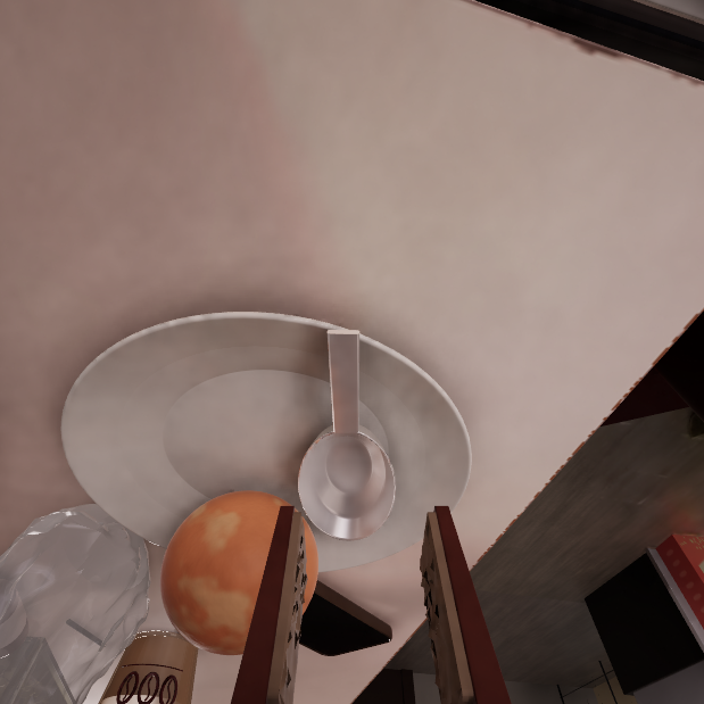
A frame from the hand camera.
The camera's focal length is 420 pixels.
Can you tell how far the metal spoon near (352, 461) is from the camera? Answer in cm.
It's roughly 21.7 centimetres from the lens.
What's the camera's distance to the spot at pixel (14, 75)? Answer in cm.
Close to 12.1 centimetres.
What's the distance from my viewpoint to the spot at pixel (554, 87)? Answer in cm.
Roughly 12.3 centimetres from the viewpoint.
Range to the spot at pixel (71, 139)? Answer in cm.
It's about 13.2 centimetres away.
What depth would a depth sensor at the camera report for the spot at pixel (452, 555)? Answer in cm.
Somewhere near 9.4 centimetres.
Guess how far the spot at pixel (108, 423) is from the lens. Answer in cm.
It's roughly 19.0 centimetres from the lens.
